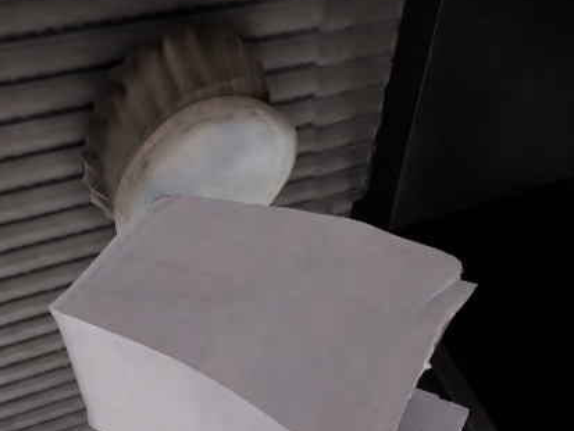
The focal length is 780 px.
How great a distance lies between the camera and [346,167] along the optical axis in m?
0.25

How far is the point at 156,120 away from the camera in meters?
0.18

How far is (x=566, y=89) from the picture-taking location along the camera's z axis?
9.53 inches

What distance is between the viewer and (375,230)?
0.459ft

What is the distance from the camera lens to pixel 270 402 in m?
0.12

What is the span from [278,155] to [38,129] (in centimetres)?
5.9

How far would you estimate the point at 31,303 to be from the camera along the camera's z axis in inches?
9.56

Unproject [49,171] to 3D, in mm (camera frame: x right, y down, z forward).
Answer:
(-59, -10, 210)

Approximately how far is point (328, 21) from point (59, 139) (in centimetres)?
7.3

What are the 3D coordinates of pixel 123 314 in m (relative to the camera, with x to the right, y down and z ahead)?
(-0.028, 0.018, 0.139)

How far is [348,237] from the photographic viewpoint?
141 mm

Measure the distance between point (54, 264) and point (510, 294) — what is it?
0.14 m

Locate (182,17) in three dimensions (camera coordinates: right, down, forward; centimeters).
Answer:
(-2.3, -4.5, 19.4)

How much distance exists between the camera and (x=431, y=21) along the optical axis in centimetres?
20.2

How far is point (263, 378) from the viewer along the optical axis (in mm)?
121
